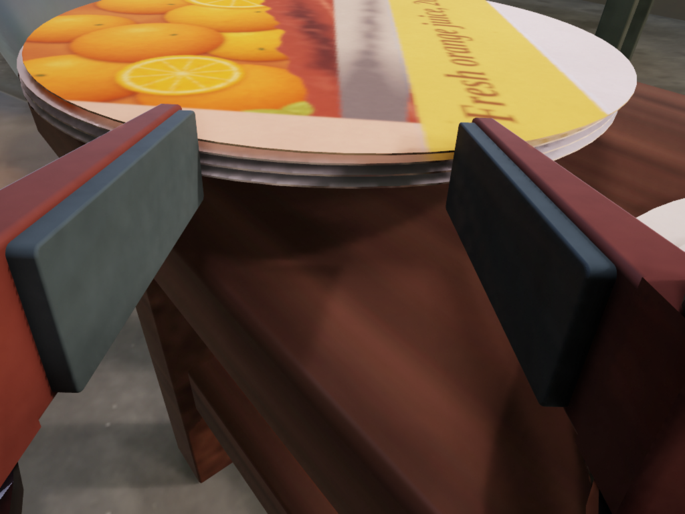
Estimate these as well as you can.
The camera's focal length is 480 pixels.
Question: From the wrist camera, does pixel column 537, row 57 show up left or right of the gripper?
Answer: right

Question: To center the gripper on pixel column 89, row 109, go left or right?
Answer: left

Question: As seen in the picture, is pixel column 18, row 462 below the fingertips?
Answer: yes

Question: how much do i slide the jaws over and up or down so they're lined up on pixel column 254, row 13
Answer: 3.1 centimeters to the left and 2.3 centimeters up

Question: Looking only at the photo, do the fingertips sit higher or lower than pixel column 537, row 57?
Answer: lower

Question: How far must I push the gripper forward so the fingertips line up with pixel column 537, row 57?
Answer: 6.8 centimeters

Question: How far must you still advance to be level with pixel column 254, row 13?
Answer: 11.4 centimeters

